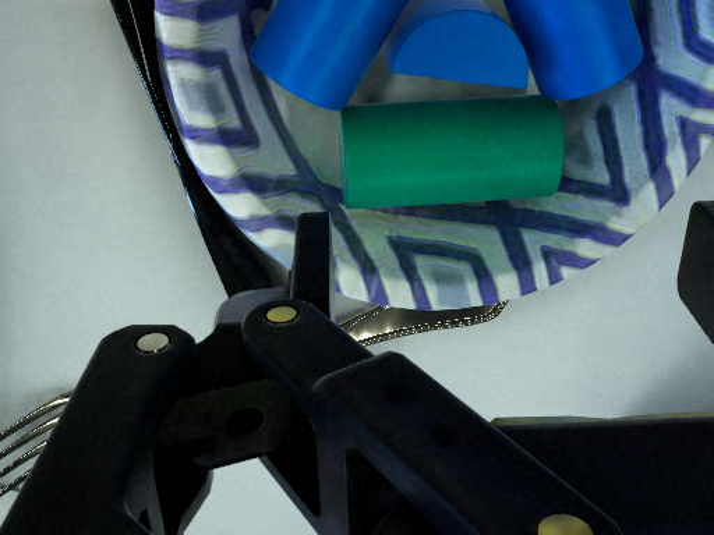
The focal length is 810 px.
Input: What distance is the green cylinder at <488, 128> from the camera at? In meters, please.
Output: The depth is 0.219 m.
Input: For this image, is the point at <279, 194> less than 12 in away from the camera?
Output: yes
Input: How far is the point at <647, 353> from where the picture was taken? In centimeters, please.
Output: 29.6 cm or so.
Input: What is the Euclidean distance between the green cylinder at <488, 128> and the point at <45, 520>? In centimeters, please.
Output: Roughly 16.3 cm in a straight line.
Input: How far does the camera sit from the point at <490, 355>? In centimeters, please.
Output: The point at <490, 355> sits about 29.1 cm away.
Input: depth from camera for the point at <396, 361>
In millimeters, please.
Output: I'd estimate 101 mm.
